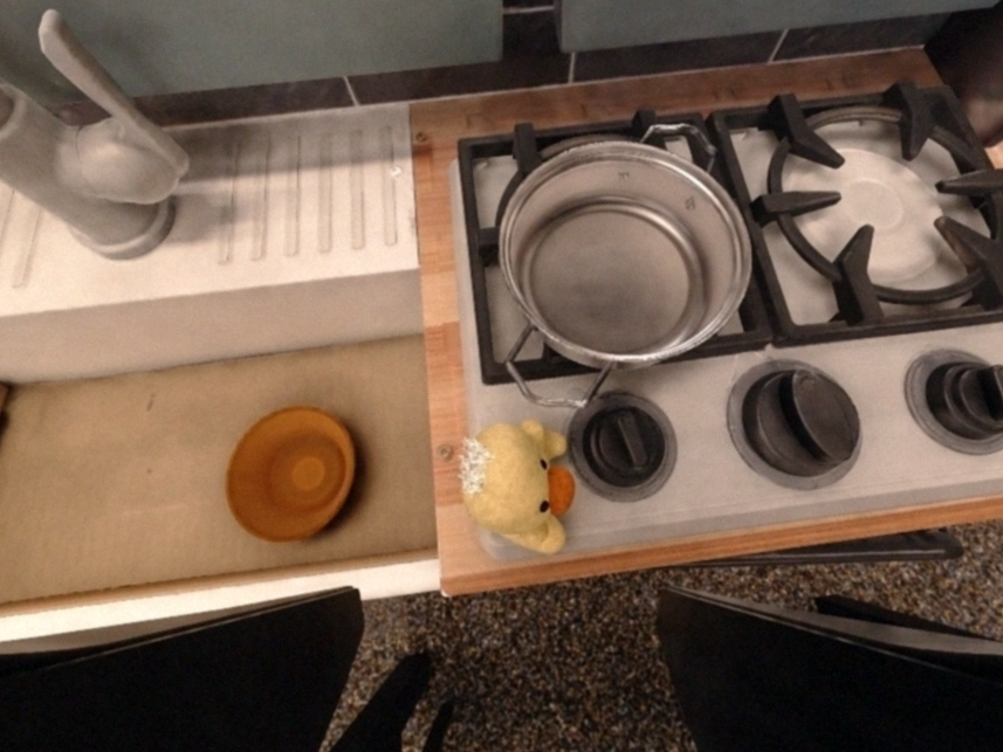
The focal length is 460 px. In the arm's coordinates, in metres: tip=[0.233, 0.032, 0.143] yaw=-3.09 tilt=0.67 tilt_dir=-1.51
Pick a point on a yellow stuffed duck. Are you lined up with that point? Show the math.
Yellow stuffed duck: pixel (515, 504)
Spot straight below the gripper: (517, 554)
Offset right in the image ≈ 0.000 m
Offset up in the image ≈ 0.021 m
Image right, in the arm's axes = (cos(yaw), sin(yaw)) = (cos(-3.09), sin(-3.09)) = (-0.999, -0.052)
Image up, in the arm's axes = (-sin(yaw), cos(yaw)) = (0.052, -0.999)
Move = offset right × image right + offset up × image up = 0.000 × (-0.999, -0.052) + 0.021 × (0.052, -0.999) = (0.001, -0.021) m
Target = tip + move = (0.233, 0.032) + (0.001, -0.021) = (0.234, 0.011) m
Length of the move = √(0.001² + (-0.021)²) = 0.021 m
Lined up (within 0.02 m)? 0.021 ≥ 0.02, so no
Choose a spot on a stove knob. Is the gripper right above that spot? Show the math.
Stove knob: pixel (957, 385)
Spot straight below the gripper: (517, 554)
Offset right in the image ≈ 0.191 m
Offset up in the image ≈ 0.070 m
Image right, in the arm's axes = (cos(yaw), sin(yaw)) = (cos(-3.09), sin(-3.09)) = (-0.999, -0.052)
Image up, in the arm's axes = (-sin(yaw), cos(yaw)) = (0.052, -0.999)
Move = offset right × image right + offset up × image up = 0.191 × (-0.999, -0.052) + 0.070 × (0.052, -0.999) = (-0.187, -0.080) m
Target = tip + move = (0.233, 0.032) + (-0.187, -0.080) = (0.046, -0.048) m
Length of the move = √((-0.187)² + (-0.080)²) = 0.203 m
Lined up (within 0.02 m)? 0.203 ≥ 0.02, so no
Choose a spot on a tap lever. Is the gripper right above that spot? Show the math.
Tap lever: pixel (148, 160)
Spot straight below the gripper: (517, 554)
Offset right in the image ≈ -0.168 m
Offset up in the image ≈ 0.171 m
Image right, in the arm's axes = (cos(yaw), sin(yaw)) = (cos(-3.09), sin(-3.09)) = (-0.999, -0.052)
Image up, in the arm's axes = (-sin(yaw), cos(yaw)) = (0.052, -0.999)
Move = offset right × image right + offset up × image up = -0.168 × (-0.999, -0.052) + 0.171 × (0.052, -0.999) = (0.177, -0.162) m
Target = tip + move = (0.233, 0.032) + (0.177, -0.162) = (0.410, -0.130) m
Length of the move = √(0.177² + (-0.162)²) = 0.240 m
Lined up (within 0.02 m)? 0.240 ≥ 0.02, so no
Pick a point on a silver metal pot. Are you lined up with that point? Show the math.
Silver metal pot: pixel (617, 254)
Spot straight below the gripper: (517, 554)
Offset right in the image ≈ 0.047 m
Offset up in the image ≈ 0.131 m
Image right, in the arm's axes = (cos(yaw), sin(yaw)) = (cos(-3.09), sin(-3.09)) = (-0.999, -0.052)
Image up, in the arm's axes = (-sin(yaw), cos(yaw)) = (0.052, -0.999)
Move = offset right × image right + offset up × image up = 0.047 × (-0.999, -0.052) + 0.131 × (0.052, -0.999) = (-0.040, -0.133) m
Target = tip + move = (0.233, 0.032) + (-0.040, -0.133) = (0.193, -0.101) m
Length of the move = √((-0.040)² + (-0.133)²) = 0.139 m
Lined up (within 0.02 m)? 0.139 ≥ 0.02, so no
